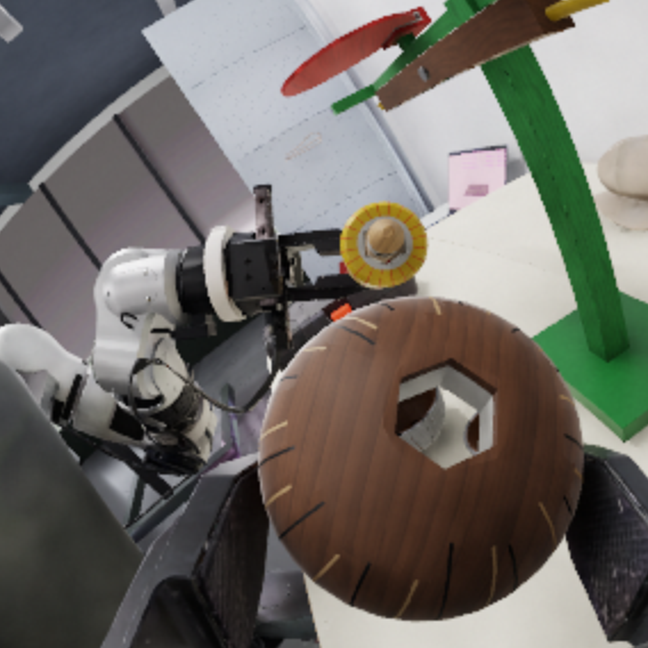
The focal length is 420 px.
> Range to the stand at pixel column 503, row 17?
0.120 m
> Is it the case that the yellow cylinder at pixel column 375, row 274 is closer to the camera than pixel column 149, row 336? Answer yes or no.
Yes
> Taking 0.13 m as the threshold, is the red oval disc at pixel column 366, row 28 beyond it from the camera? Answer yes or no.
Yes
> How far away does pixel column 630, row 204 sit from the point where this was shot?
0.454 m
